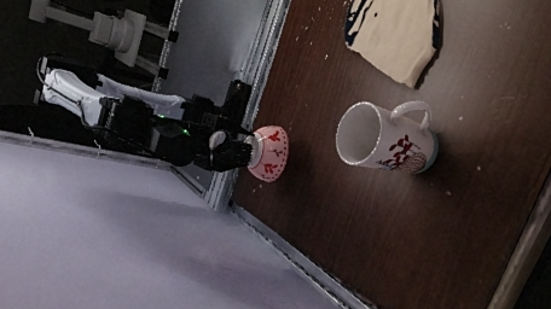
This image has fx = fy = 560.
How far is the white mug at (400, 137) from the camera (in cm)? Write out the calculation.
Actual span ≈ 15.5 cm
Opposite edges: (335, 137), (437, 137)
Span in the image = 437 − 335 = 102 px
Depth = focal length × actual span ÷ span in the image = 560 × 15.5 ÷ 102 = 85.1 cm
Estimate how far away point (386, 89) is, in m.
0.956
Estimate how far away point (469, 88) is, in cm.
82.0
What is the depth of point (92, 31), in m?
1.821
